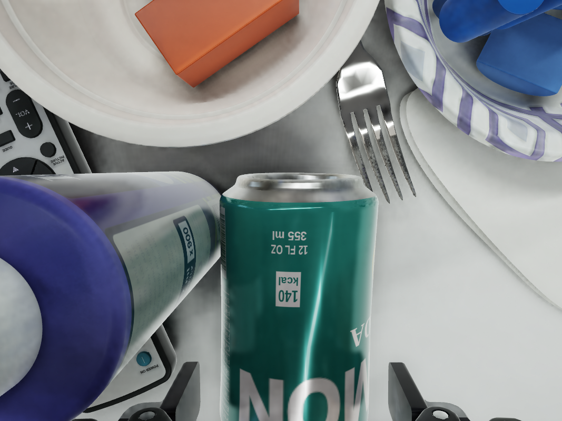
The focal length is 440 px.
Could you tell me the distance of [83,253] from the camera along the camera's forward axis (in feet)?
0.260

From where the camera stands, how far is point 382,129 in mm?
211

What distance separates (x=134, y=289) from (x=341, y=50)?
106 mm

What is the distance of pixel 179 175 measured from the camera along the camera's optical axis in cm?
18.4

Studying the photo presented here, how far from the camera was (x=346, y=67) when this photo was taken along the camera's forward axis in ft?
0.654

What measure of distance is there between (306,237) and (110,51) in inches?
5.13

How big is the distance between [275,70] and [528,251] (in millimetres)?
149

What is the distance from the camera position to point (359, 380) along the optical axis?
17.0cm

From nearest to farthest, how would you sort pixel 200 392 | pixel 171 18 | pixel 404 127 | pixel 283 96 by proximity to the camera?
pixel 283 96, pixel 171 18, pixel 404 127, pixel 200 392

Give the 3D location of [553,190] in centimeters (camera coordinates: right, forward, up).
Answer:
(13.2, 20.7, 1.0)

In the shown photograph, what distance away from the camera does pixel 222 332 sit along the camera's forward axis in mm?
181

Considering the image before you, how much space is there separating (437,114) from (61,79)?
159 millimetres

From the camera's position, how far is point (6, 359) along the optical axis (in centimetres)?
6.8

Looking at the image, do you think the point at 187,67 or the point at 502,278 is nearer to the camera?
the point at 187,67

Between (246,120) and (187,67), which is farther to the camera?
(187,67)

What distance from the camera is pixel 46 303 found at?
77 millimetres

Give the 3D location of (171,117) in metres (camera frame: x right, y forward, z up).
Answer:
(-0.040, 0.164, 0.035)
